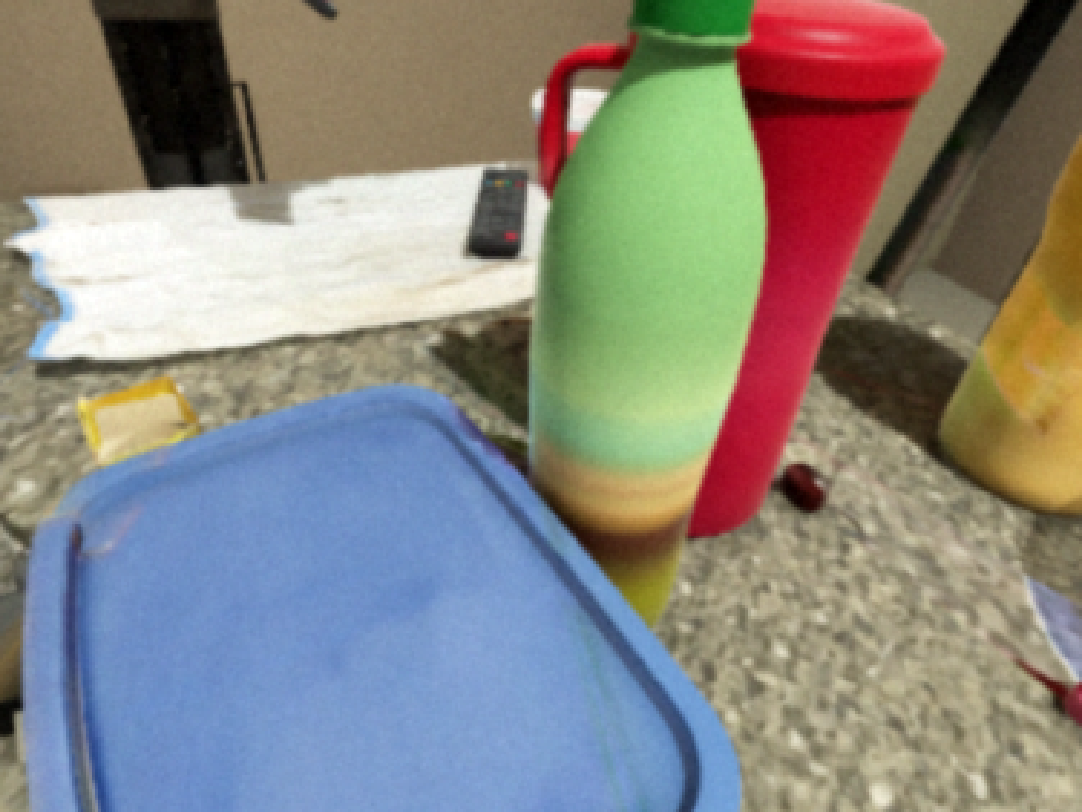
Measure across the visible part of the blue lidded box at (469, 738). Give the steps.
Actual size ≈ 16.8 cm
Edges: (28, 806), (707, 702)
Size in pixels = √((707 - 28)² + (806 - 702)²) = 687 px
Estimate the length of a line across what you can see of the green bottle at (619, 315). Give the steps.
Actual size ≈ 6.5 cm
Edges: (535, 302), (747, 337)
Size in pixels = √((747 - 535)² + (337 - 302)²) = 215 px
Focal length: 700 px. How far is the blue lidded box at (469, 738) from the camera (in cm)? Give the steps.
Distance = focal length · actual size / size in pixels = 700 · 16.8 / 687 = 17.1 cm
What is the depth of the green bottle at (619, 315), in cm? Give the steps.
Distance = focal length · actual size / size in pixels = 700 · 6.5 / 215 = 21.2 cm
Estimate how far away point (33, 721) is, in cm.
17.5
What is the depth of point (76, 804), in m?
0.16
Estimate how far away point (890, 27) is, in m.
0.22
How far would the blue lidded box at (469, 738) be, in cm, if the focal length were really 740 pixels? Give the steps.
Distance = focal length · actual size / size in pixels = 740 · 16.8 / 687 = 18.1 cm
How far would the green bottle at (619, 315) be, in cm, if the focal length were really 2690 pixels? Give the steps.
Distance = focal length · actual size / size in pixels = 2690 · 6.5 / 215 = 81.3 cm
